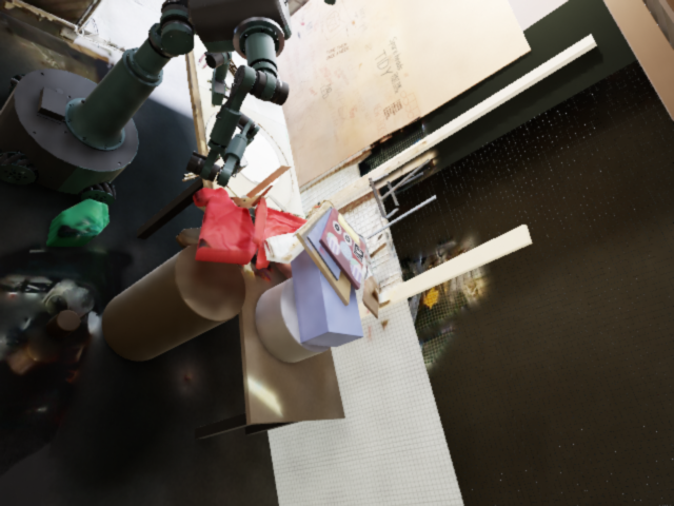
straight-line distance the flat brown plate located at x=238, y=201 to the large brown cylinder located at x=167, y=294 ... 0.45 meters
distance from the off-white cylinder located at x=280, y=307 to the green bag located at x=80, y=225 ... 0.93 meters
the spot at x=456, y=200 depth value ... 2.17 meters
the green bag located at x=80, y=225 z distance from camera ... 1.95 meters
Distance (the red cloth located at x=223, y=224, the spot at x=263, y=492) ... 1.34 meters
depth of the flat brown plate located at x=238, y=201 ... 1.85 meters
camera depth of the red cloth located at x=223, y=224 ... 1.72 meters
